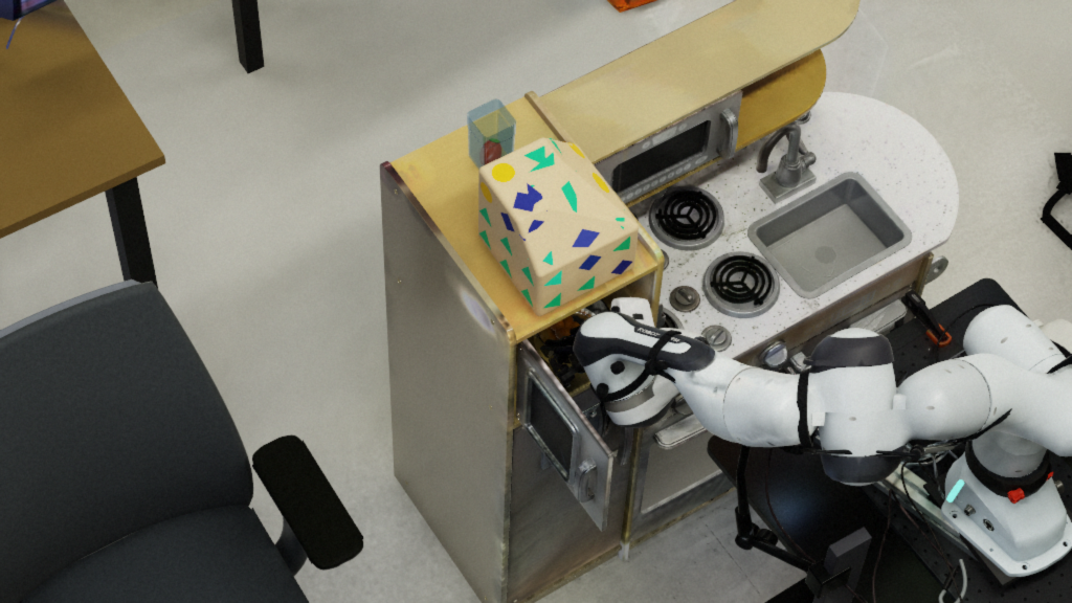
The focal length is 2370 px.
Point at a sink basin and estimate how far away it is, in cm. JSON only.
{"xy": [858, 217], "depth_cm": 433.3}
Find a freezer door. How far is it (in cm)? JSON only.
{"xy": [542, 396], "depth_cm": 362.0}
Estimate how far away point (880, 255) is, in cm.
420.7
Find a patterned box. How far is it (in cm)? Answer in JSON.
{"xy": [549, 261], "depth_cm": 350.1}
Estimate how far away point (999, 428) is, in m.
3.343
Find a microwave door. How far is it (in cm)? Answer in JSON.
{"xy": [660, 158], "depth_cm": 392.0}
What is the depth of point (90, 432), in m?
3.730
